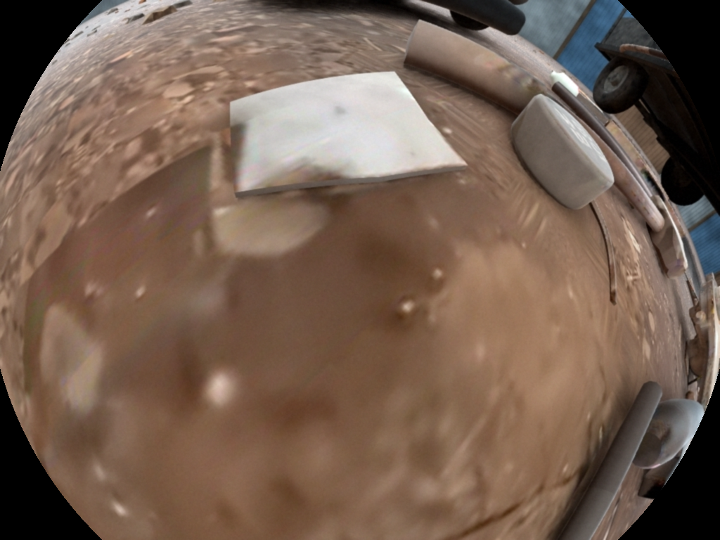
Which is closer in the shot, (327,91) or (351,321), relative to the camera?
(351,321)

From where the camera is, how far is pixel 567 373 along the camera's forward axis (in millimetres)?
67

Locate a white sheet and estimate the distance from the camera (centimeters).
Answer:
(330, 141), 7.8 centimeters

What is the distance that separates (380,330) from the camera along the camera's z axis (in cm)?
6.0

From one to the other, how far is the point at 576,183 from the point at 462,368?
10.8cm

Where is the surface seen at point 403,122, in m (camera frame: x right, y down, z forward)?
(0.018, -0.060, 0.092)

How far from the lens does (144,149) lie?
6.6 centimetres

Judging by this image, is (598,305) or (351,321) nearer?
(351,321)

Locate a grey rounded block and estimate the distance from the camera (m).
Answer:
[572, 157], 0.081 m

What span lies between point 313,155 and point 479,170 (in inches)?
2.73

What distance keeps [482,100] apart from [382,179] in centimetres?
13.0

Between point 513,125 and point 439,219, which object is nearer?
point 439,219

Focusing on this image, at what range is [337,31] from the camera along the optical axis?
0.483 ft

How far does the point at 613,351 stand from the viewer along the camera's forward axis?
77mm

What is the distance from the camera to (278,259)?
2.44 inches

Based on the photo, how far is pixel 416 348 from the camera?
60 millimetres

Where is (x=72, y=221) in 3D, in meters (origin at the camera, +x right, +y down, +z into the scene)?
(-0.103, -0.017, 0.049)

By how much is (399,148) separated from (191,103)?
94 millimetres

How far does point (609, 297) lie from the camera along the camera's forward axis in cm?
9.0
